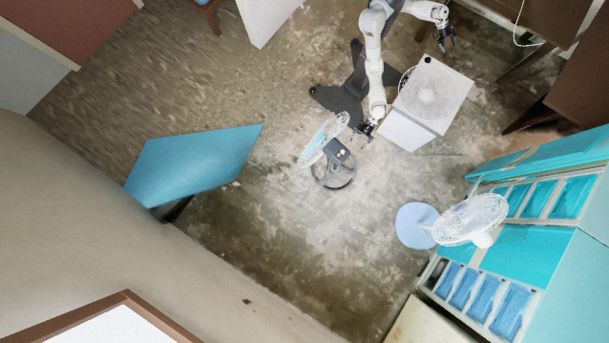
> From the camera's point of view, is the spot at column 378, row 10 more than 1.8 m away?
no
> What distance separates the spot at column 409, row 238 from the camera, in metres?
2.35
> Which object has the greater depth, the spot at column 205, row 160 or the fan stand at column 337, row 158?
spot at column 205, row 160
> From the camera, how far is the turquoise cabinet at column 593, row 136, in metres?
1.40
